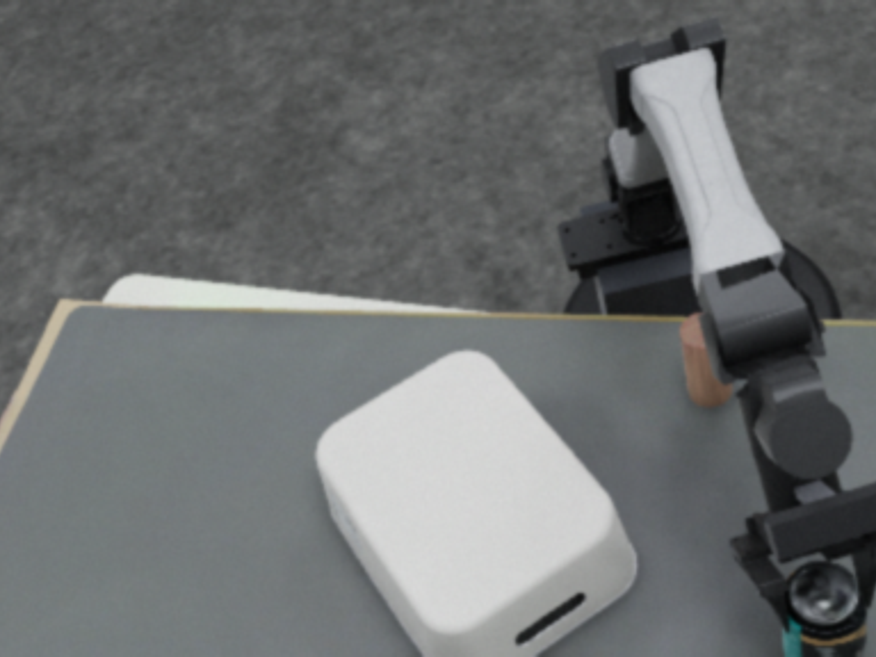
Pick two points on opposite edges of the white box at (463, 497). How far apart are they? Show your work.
Physical span ≈ 28.9 cm
Opposite edges: (390, 387), (558, 640)
Apparent span = sqrt((558 - 390)^2 + (640 - 387)^2) = 304 px
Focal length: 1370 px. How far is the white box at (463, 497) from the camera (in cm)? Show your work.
Depth = focal length * physical span / apparent span = 1370 * 28.9 / 304 = 130.2 cm
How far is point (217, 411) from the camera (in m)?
1.458
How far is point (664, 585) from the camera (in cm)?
123.2
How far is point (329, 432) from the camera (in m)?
1.295
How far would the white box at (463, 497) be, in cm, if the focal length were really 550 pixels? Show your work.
Depth = focal length * physical span / apparent span = 550 * 28.9 / 304 = 52.3 cm
